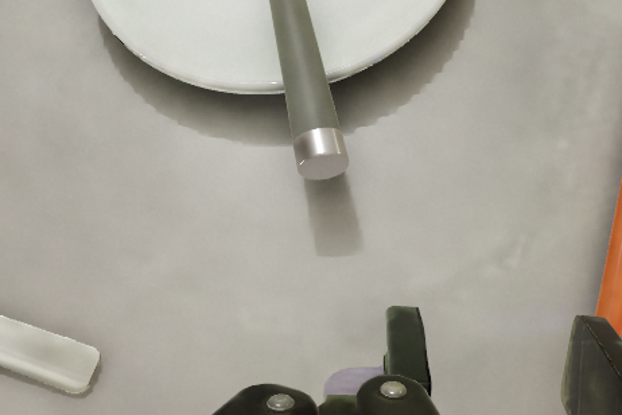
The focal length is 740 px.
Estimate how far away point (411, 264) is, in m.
0.24
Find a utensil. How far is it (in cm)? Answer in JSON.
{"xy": [69, 355], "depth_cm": 23.1}
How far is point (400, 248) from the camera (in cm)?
23.7
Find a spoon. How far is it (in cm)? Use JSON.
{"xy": [304, 61], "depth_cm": 23.0}
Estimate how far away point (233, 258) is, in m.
0.24
